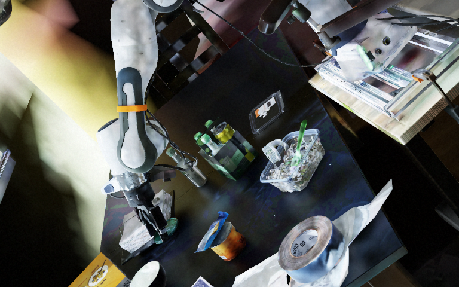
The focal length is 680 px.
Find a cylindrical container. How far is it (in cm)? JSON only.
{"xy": [234, 239], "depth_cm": 177.9}
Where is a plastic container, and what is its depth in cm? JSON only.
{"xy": [261, 122], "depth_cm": 225.7}
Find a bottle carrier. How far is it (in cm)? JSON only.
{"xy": [221, 162], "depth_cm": 206.2}
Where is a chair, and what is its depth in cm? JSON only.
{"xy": [201, 22], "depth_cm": 328.9}
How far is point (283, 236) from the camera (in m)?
1.708
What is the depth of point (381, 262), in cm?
140.4
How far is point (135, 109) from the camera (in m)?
1.638
